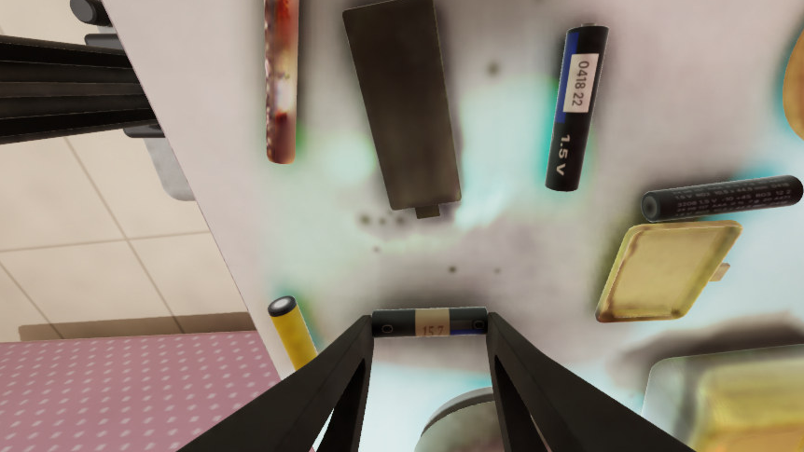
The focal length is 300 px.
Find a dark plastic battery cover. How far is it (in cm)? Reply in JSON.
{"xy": [408, 160], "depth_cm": 9.6}
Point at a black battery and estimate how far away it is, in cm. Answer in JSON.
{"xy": [381, 326], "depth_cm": 11.0}
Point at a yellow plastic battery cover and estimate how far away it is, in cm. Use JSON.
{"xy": [678, 254], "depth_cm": 10.5}
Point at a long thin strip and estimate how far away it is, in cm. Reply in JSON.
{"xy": [284, 53], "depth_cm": 8.0}
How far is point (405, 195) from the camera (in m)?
0.101
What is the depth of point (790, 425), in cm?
10.6
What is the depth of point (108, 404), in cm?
69.2
